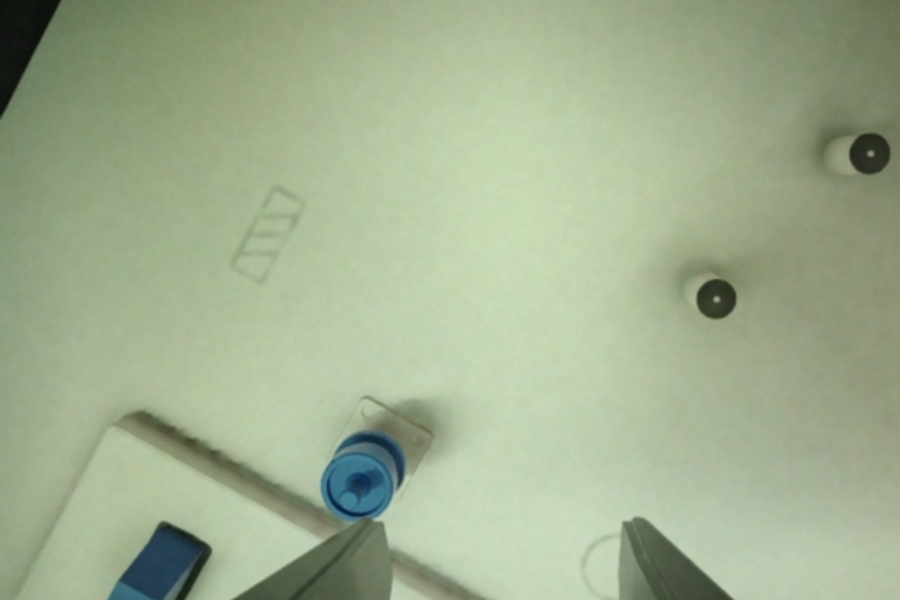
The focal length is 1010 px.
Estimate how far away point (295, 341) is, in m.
0.212
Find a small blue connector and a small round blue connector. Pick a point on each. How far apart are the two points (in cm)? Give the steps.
Small blue connector: at (177, 554), depth ~ 20.3 cm
Small round blue connector: at (356, 475), depth ~ 18.9 cm
Offset in the image plane ~ 4.3 cm
Depth offset = 20.3 - 18.9 = 1.4 cm
Straight-line distance = sqrt(offset in the image plane**2 + depth offset**2) = sqrt(4.3**2 + 1.4**2) = 4.5 cm
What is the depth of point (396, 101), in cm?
20.6
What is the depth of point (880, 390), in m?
0.213
